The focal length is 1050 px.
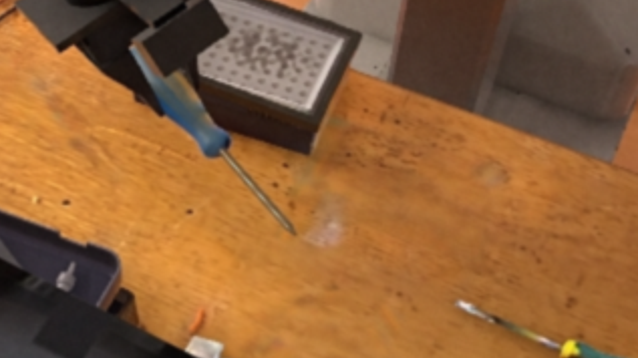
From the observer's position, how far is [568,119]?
58.17 inches

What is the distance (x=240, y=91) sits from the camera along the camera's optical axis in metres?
0.725

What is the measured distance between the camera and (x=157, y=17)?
0.534 meters

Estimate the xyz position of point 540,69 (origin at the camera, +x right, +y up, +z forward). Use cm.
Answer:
(30.5, 15.1, 145.6)

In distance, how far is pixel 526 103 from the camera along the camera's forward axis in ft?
4.889

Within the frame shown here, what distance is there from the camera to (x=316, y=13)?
1.576 metres

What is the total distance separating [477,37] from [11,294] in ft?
3.034

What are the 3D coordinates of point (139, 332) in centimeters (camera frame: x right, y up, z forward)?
(-7.2, -6.2, 42.0)

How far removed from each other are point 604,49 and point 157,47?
3.228ft

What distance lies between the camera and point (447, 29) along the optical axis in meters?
1.277

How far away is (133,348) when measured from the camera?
0.412 m

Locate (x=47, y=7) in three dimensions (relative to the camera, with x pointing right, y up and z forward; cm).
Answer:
(-15.6, 9.9, 60.2)

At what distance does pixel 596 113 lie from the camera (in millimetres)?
1468

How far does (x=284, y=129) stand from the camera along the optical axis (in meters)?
0.746
